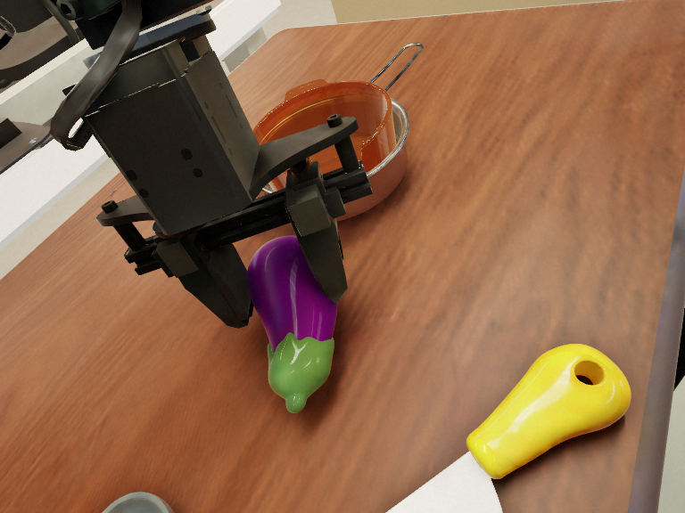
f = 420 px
The distance between the lens and the purple eggplant at (310, 345) is 0.159 m.
The camera is separated from the yellow-handled knife at (547, 416) by 0.133 m.
From the look of it, the spot at pixel (91, 391) is 0.213 m from the camera.
From the lens, the spot at pixel (161, 63) is about 0.101 m away.
In this image, the depth of the spot at pixel (669, 126) is roughly 0.216 m.
Along the viewing axis, the spot at pixel (328, 28) lies beyond the spot at pixel (623, 390) by 0.309 m.
